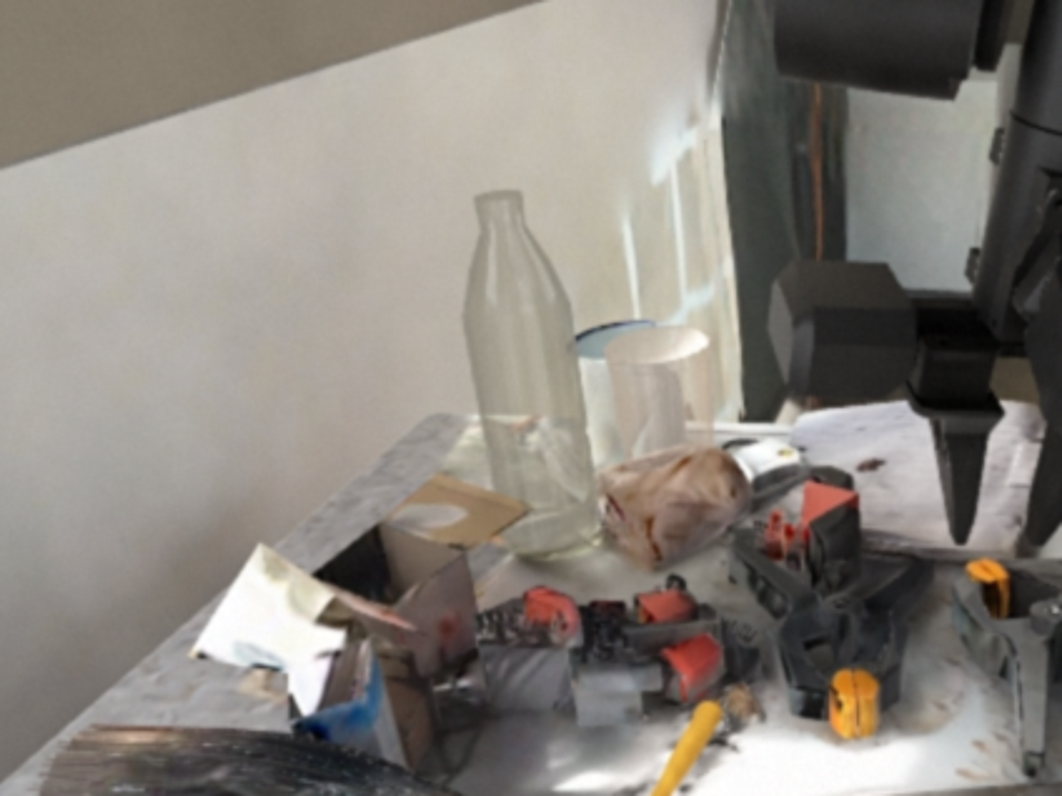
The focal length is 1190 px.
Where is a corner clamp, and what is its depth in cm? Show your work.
Pixel: (517, 639)
Edge pixels: (521, 598), (544, 710)
Size in the image = √((544 − 521)² + (710 − 598)²) = 114 px
Actual size ≈ 6.2 cm
Depth = focal length × actual size / size in the image = 1190 × 6.2 / 114 = 64.7 cm
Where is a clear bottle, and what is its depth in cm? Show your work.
Pixel: (542, 374)
Edge pixels: (494, 190), (559, 547)
Size in the image = √((559 − 494)² + (547 − 190)²) = 363 px
Actual size ≈ 21.9 cm
Depth = focal length × actual size / size in the image = 1190 × 21.9 / 363 = 71.8 cm
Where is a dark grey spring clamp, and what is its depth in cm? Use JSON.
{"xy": [1050, 629], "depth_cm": 57.4}
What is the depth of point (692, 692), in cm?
60.4
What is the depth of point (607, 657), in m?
0.596
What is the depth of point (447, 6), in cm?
131.6
